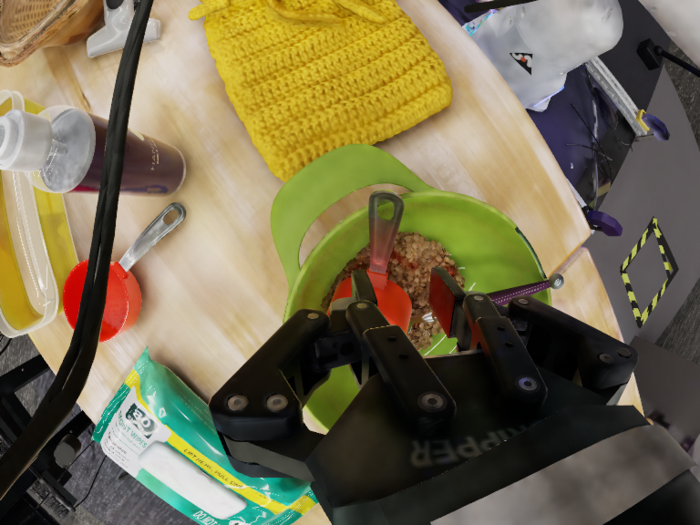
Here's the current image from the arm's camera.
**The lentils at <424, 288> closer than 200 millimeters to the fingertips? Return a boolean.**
true

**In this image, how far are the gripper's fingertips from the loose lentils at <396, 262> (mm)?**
93 millimeters.

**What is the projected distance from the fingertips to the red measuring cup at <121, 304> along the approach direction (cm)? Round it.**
9 centimeters along the approach axis.

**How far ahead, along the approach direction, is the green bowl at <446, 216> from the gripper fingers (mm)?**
Something like 73 millimeters.

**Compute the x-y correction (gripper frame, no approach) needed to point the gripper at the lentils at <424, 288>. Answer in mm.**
The in-plane displacement from the gripper axis to the lentils at <424, 288> amounts to 43 millimeters right and 45 millimeters down.

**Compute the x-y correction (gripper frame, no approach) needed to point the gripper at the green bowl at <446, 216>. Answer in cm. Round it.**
The gripper should go 5 centimeters right and 2 centimeters up.

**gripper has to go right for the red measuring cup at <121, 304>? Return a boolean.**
false

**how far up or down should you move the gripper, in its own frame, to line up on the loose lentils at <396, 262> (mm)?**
For the arm to point straight at the loose lentils at <396, 262>, its up/down shift in the gripper's frame is 21 millimeters down.

